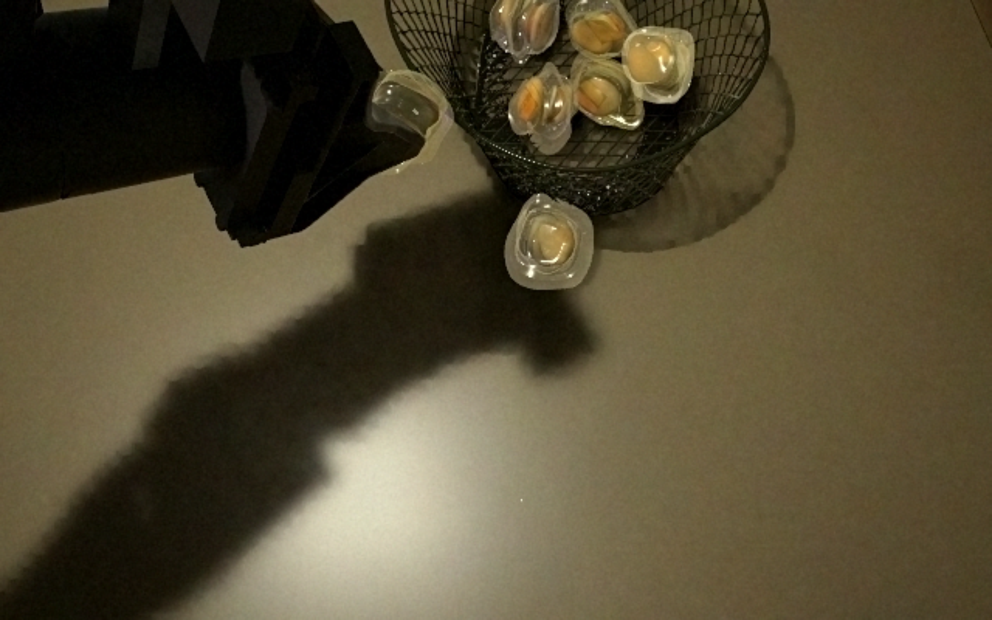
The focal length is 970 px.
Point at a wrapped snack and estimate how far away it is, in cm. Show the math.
Position in the image: (549, 234)
Endpoints: (535, 289), (565, 201)
Size in pixels = √((565 − 535)² + (289 − 201)²) = 93 px
Physical size ≈ 5.3 cm
Distance from the camera = focal length × physical size / size in pixels = 970 × 5.3 / 93 = 55.3 cm
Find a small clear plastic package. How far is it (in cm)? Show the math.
Position in the image: (546, 123)
Endpoints: (521, 134), (572, 83)
Size in pixels = √((572 − 521)² + (134 − 83)²) = 72 px
Physical size ≈ 4.1 cm
Distance from the camera = focal length × physical size / size in pixels = 970 × 4.1 / 72 = 55.2 cm
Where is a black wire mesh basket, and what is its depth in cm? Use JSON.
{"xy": [501, 135], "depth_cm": 57.6}
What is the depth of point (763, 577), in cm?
50.3
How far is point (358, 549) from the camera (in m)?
0.515
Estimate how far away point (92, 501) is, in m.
0.528
